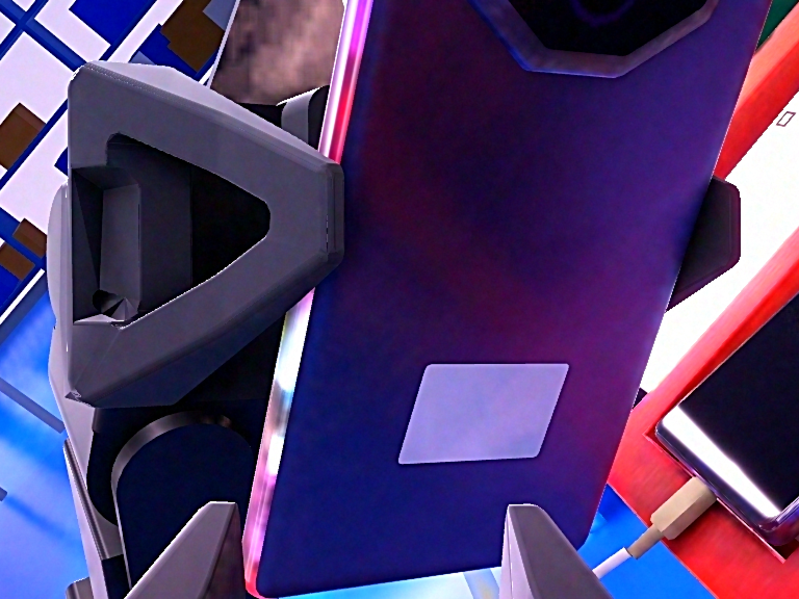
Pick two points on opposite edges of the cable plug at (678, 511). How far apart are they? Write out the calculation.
Real size ≈ 3.0 cm
Edge pixels: (631, 555), (707, 486)
Size in the image = √((707 − 631)² + (555 − 486)²) = 103 px
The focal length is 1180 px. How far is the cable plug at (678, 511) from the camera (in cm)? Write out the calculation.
Depth = focal length × real size ÷ size in the image = 1180 × 3.0 ÷ 103 = 34.4 cm
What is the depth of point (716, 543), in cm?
33.6
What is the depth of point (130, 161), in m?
0.223
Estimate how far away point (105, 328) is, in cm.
22.1
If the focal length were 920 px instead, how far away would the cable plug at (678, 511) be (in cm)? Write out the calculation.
Depth = focal length × real size ÷ size in the image = 920 × 3.0 ÷ 103 = 26.8 cm
